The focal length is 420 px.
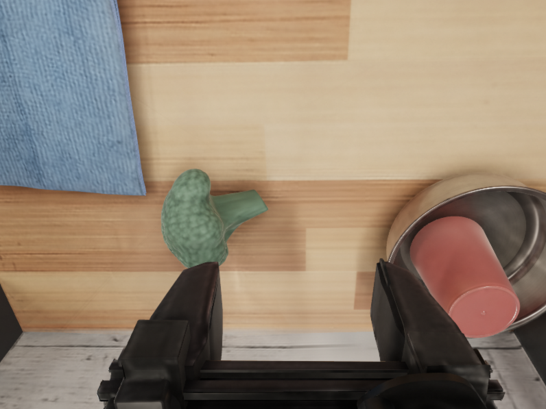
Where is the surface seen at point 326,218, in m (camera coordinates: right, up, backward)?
(0.030, -0.008, -0.232)

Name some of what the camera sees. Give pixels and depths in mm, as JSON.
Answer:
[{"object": "red cup", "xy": [450, 268], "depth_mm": 198}, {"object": "green toy broccoli", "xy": [212, 218], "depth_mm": 187}]

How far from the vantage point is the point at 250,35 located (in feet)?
0.617

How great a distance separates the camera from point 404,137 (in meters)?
0.207

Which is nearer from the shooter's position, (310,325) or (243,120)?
(243,120)

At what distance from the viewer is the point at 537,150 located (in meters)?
0.207

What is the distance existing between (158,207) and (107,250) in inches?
1.78

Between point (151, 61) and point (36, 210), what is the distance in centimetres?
11.1

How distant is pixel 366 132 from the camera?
207 millimetres

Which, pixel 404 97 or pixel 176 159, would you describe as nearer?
pixel 404 97

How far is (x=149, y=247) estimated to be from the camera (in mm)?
246

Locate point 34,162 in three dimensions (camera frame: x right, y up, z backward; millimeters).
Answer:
(-120, 21, -214)

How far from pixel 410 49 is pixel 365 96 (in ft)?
0.091

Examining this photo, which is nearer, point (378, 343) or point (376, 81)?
point (378, 343)

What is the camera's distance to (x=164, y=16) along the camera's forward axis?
0.610ft

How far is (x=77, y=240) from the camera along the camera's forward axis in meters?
0.246

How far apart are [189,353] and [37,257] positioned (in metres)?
0.191

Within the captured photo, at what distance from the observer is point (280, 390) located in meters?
0.100
